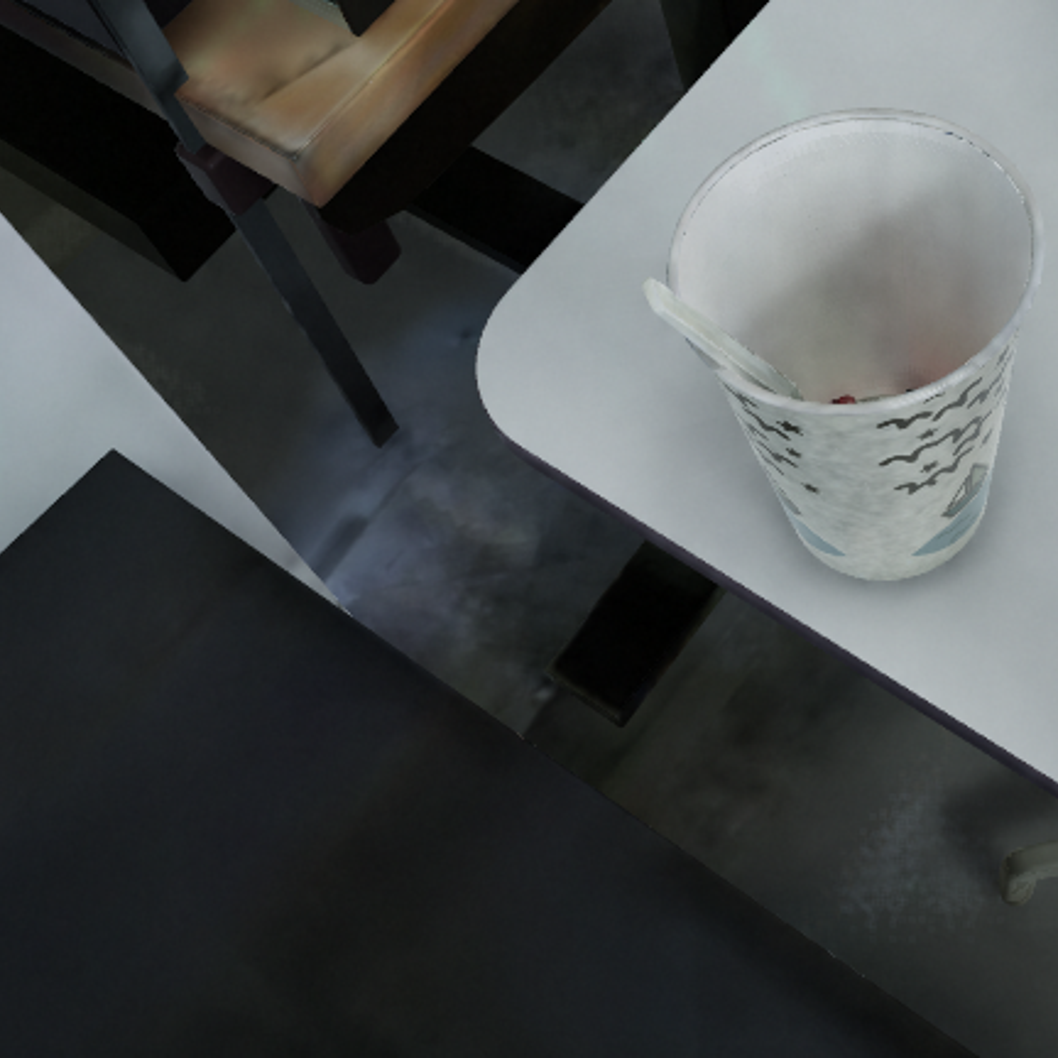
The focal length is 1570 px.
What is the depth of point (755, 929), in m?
0.673
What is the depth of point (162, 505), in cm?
83.3
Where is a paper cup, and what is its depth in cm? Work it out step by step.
Location: (846, 233)
Endpoints: (791, 523), (893, 108)
Span in pixels = sqrt((893 - 791)^2 + (523 - 108)^2) = 427 px
True span ≈ 11.3 cm
Distance = focal length * true span / span in pixels = 1570 * 11.3 / 427 = 41.5 cm
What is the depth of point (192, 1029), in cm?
68.6
